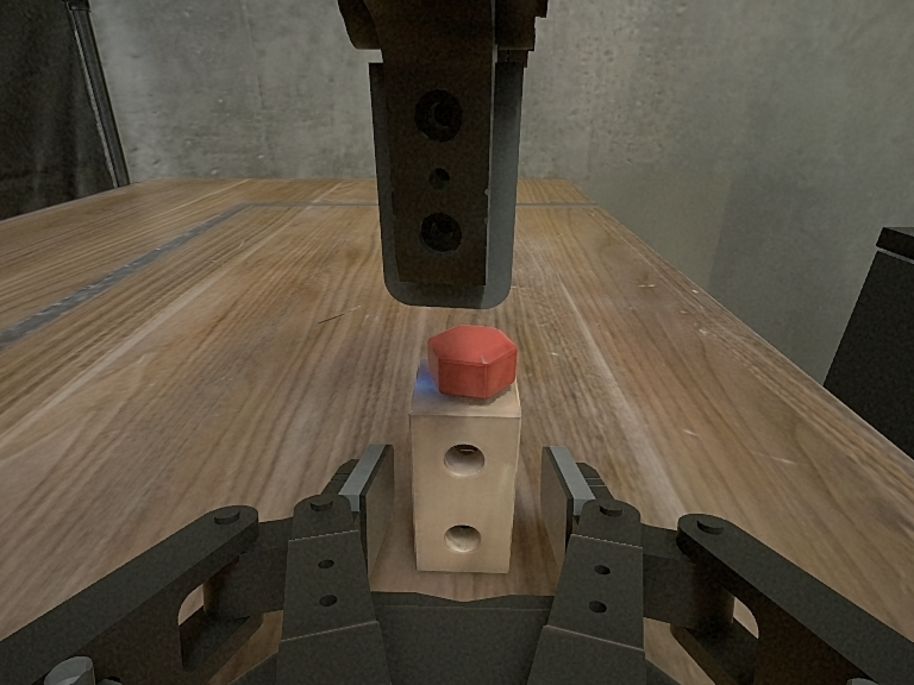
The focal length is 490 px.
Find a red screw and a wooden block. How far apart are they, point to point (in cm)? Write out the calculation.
Red screw: at (462, 368), depth ≈ 12.6 cm
Wooden block: at (475, 486), depth ≈ 13.9 cm
Gap across the image ≈ 3.5 cm
Depth gap = 13.9 − 12.6 = 1.3 cm
Straight-line distance = √(gap across the image² + depth gap²) = √(3.5² + 1.3²) = 3.7 cm
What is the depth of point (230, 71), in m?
0.82
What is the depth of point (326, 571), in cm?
7.6
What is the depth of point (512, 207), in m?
0.08
